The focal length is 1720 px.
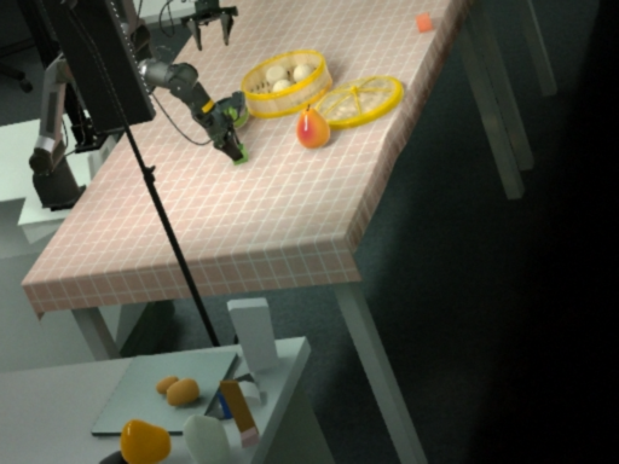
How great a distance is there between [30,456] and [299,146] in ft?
3.521

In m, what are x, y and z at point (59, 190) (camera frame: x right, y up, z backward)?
(-0.603, 0.101, -4.153)

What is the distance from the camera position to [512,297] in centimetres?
456.6

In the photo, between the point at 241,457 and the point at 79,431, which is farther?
the point at 79,431

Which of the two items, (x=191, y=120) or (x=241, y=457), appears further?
(x=191, y=120)

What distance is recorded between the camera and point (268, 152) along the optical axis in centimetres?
403.5

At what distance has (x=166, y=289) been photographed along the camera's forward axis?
3.784 meters

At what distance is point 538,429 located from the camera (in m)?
4.054

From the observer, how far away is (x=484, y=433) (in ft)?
13.490

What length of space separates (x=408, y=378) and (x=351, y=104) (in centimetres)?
78.6

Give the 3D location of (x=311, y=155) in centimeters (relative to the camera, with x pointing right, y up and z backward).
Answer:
(0.4, 17.6, -395.1)

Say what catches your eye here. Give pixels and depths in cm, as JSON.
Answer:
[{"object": "woven steamer lid", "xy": [382, 93], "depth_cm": 404.7}, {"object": "orange toy pear", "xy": [314, 125], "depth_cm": 393.7}]

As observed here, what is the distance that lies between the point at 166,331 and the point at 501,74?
122.7 centimetres

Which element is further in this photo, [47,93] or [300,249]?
[47,93]

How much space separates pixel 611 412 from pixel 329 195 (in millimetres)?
871

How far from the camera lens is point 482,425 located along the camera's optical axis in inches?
162.88

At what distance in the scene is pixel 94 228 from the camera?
4001 millimetres

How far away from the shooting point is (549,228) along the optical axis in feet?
15.738
